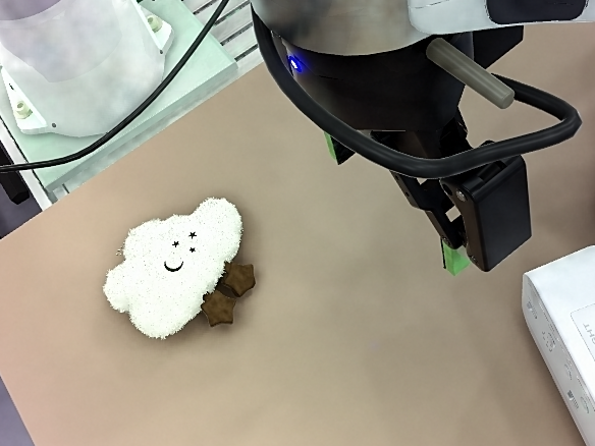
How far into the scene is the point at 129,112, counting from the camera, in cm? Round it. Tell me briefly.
It's roughly 81 centimeters from the lens.

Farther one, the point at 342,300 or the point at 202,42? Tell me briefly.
The more distant is the point at 202,42.

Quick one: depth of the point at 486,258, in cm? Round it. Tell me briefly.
Approximately 34 centimeters.

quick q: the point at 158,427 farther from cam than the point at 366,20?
Yes.

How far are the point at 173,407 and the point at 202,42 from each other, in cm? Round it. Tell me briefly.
I'd say 46 centimeters.

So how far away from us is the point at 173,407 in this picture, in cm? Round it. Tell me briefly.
Approximately 51 centimeters.

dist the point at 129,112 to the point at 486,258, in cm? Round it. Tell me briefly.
approx 55 centimeters

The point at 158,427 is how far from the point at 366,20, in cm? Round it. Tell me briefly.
It's about 34 centimeters.

